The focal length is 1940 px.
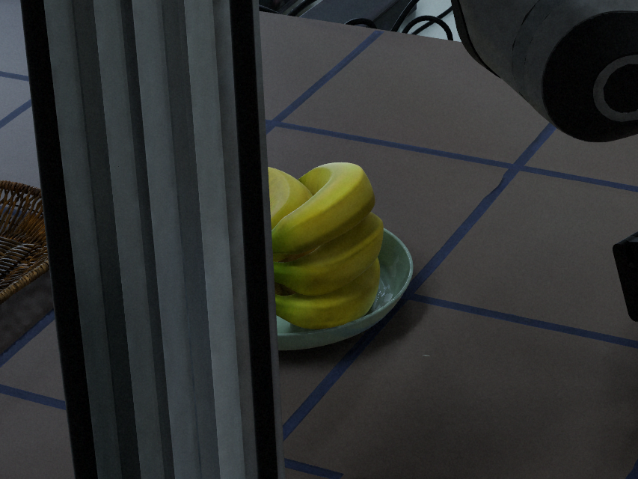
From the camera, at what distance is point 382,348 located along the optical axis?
1.461 metres

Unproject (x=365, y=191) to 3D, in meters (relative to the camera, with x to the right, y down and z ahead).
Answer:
(0.034, -0.036, 1.440)

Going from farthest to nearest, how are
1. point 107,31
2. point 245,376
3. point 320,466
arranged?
point 320,466 > point 245,376 > point 107,31

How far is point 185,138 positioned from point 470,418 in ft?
2.556

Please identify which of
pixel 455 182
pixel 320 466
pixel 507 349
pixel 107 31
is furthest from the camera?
pixel 455 182

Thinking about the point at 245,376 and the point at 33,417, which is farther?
the point at 33,417

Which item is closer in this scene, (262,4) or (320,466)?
(320,466)

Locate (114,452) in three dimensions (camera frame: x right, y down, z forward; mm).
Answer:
(-73, 77, 697)

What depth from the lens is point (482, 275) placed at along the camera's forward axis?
155.0 centimetres

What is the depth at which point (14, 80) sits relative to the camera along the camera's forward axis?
1923 millimetres

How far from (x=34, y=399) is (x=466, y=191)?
0.454m

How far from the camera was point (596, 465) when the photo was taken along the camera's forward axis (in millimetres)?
1320

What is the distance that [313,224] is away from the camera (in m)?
1.395

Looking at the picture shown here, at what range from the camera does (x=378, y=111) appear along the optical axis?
1.826 m

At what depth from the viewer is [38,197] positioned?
5.330 feet

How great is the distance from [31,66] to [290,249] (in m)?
0.772

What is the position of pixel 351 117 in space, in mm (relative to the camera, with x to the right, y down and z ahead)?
(31, -115, 1818)

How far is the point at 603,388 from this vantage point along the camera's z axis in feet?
4.599

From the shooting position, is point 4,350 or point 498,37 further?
point 4,350

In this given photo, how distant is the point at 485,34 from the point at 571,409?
286 mm

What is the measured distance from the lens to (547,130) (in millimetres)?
1776

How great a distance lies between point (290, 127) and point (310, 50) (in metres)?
0.180

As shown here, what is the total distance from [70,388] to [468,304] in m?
0.849
